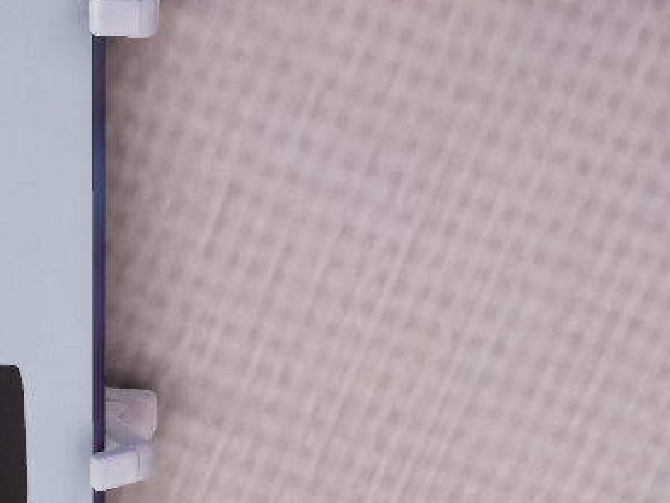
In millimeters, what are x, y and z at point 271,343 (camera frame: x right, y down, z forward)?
(-21, 31, 418)

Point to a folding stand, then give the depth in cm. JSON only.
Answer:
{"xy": [132, 454], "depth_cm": 38.1}

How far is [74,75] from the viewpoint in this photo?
356 mm

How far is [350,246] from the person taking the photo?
1.336 ft

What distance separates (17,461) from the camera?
14.5cm

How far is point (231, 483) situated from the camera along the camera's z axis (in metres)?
0.433

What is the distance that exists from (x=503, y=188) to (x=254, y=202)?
3.25 inches

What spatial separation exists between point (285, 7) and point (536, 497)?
7.45 inches

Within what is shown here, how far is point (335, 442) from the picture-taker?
0.426 m

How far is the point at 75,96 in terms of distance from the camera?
358 mm

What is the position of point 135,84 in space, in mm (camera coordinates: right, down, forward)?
(-65, -55, 397)

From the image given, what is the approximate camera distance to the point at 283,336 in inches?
16.42

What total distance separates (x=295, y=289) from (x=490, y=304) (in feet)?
0.216

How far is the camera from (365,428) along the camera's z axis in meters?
0.424

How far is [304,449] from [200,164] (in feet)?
0.348
